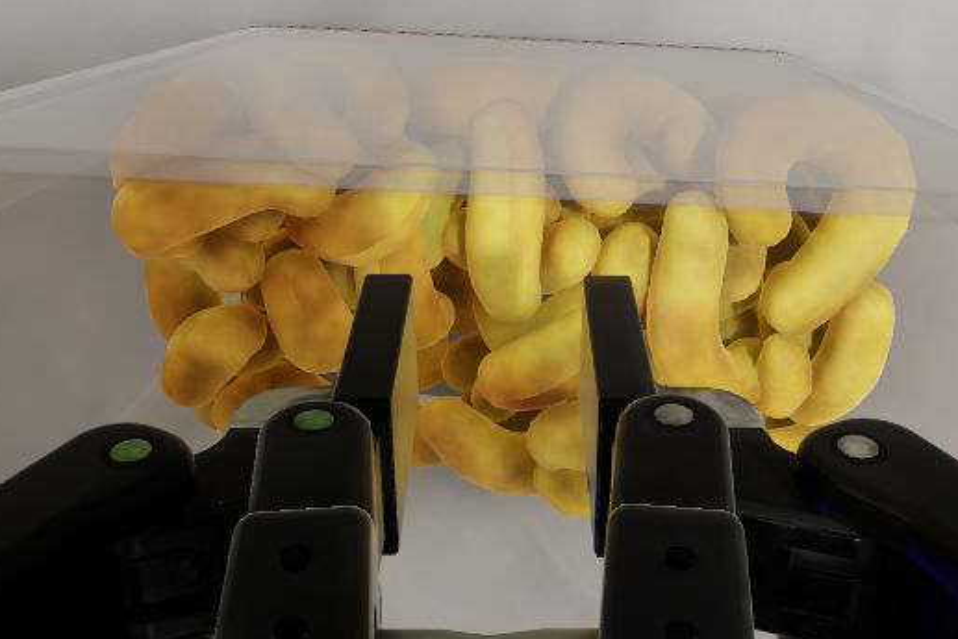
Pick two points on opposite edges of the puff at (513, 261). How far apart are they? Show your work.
Physical size ~ 1.3 cm
Endpoints: (467, 260), (539, 263)
Size in pixels = sqrt((539 - 467)**2 + (263 - 260)**2) = 72 px
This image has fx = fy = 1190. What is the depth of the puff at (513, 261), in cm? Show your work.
Depth = focal length * physical size / size in pixels = 1190 * 1.3 / 72 = 21.5 cm
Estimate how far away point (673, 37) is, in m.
0.248
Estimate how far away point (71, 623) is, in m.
0.123
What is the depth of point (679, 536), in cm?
10.1
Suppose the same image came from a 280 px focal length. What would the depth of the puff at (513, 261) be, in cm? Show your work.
Depth = focal length * physical size / size in pixels = 280 * 1.3 / 72 = 5.1 cm
